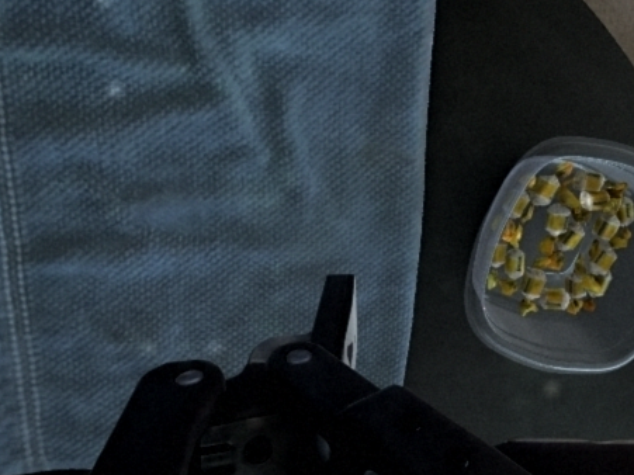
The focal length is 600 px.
Operator: the depth at the surface at x=40, y=52 (millimetres)?
Robot: 381
Operator: What's the camera's distance to the surface at x=485, y=373 (millimetres)?
Robot: 510
Operator: Measure the straight-line distance from the surface at x=485, y=373 to the surface at x=360, y=255. In millimetres, please.
Robot: 163
